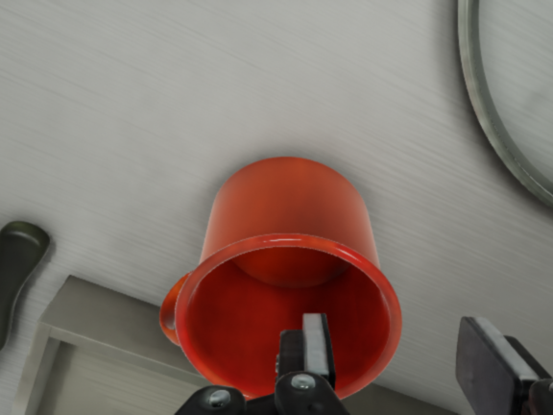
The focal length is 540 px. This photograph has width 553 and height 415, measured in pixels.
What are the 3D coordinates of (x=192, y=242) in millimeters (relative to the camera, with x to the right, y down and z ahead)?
(-45, 19, 289)

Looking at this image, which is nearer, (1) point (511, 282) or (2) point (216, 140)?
(2) point (216, 140)

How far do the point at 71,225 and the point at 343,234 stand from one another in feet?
0.52

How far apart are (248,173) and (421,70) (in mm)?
90

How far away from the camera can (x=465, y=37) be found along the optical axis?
0.21 meters

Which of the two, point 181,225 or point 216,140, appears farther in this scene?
point 181,225

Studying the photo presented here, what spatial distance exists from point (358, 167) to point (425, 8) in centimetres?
7.7

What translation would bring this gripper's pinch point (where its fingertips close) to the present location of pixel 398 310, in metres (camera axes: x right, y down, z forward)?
(0.012, -0.002, 0.040)

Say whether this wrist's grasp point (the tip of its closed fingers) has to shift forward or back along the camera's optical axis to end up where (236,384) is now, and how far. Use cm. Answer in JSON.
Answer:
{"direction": "forward", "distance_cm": 7.0}

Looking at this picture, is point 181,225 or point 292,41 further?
point 181,225

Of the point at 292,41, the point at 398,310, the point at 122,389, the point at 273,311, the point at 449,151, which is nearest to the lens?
the point at 398,310

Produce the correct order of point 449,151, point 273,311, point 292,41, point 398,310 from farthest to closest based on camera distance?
point 273,311 → point 449,151 → point 292,41 → point 398,310

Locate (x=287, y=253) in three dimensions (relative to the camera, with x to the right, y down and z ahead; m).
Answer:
(0.006, 0.024, 0.285)

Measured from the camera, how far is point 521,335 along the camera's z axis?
31.0 centimetres

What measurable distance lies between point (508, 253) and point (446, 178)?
0.06m

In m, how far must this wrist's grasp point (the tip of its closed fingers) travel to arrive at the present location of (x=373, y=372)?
0.06

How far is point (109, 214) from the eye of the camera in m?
0.28

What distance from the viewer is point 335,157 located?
0.26 metres

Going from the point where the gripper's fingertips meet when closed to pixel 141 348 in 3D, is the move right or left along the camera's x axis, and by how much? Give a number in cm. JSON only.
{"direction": "left", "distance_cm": 10.5}

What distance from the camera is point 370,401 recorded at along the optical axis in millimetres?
321

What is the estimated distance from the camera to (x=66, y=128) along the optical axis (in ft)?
0.85

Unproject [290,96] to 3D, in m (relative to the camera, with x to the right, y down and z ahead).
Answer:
(0.006, -0.050, 0.244)

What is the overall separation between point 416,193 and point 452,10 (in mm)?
87

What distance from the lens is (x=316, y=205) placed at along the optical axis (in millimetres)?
219

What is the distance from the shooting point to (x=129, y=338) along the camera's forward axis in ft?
0.93

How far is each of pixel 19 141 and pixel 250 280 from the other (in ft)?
0.44

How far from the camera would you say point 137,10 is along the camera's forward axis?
0.23 m
